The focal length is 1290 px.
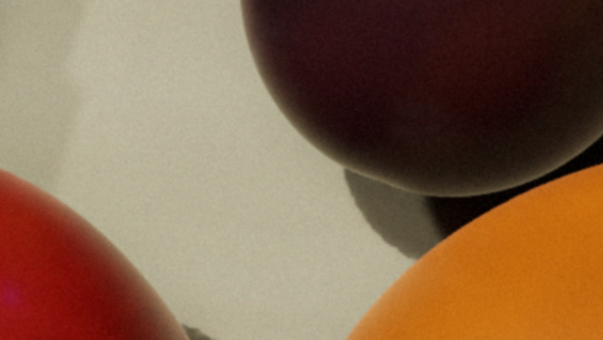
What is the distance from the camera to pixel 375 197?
189 mm

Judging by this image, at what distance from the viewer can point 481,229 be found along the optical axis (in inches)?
4.31

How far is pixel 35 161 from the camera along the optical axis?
22.7cm

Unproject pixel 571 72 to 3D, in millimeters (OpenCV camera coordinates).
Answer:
(29, -10, 145)

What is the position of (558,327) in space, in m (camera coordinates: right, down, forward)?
(0.018, 0.011, 0.092)

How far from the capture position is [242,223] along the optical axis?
0.199 m

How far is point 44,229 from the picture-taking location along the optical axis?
144 mm

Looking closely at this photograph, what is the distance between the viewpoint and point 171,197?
0.208m

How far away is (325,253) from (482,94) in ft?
0.171

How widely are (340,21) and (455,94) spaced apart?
1.5cm

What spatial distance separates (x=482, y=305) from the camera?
98mm

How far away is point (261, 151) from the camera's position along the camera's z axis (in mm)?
203

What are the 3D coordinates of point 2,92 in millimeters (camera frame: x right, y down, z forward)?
(-56, -15, 239)

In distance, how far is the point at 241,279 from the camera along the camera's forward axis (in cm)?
19.5
